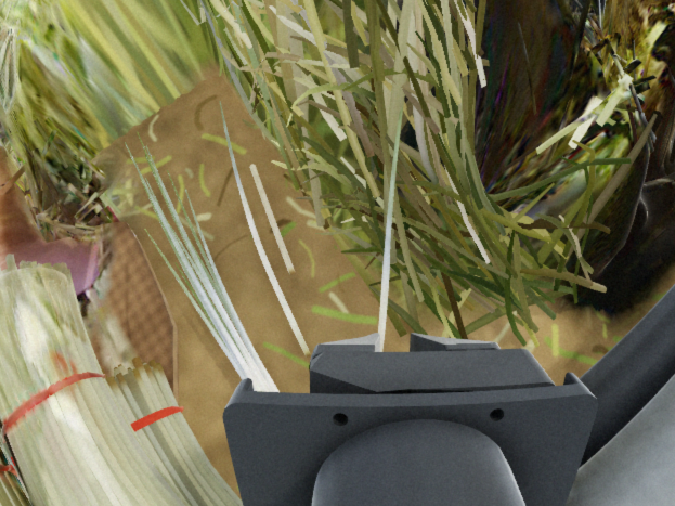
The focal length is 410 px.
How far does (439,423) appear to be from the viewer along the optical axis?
0.094 meters

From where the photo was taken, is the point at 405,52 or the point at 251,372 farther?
the point at 251,372

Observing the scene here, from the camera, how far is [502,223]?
24.8 cm

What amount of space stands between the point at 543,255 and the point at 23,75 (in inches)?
16.81

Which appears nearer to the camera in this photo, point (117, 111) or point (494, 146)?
point (494, 146)

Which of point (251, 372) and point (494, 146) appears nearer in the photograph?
point (494, 146)

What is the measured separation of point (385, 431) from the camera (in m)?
0.094

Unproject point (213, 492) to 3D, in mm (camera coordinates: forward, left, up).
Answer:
(228, 82, -152)

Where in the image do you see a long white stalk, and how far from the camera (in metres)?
[263,197], 0.329 metres

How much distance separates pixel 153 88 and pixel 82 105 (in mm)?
69

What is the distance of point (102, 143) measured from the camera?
1.175 feet

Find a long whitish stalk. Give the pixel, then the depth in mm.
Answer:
(386, 255), 231 mm

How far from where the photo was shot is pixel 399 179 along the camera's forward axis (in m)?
0.231

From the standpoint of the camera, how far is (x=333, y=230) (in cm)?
30.7

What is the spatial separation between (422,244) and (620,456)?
0.168 metres

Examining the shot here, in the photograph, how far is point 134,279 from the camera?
0.302 m

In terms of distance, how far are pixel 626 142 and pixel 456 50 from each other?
0.100 metres

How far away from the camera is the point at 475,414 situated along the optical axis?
0.094m

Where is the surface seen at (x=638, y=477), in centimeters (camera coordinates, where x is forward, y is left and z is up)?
(10.6, -10.8, -8.1)
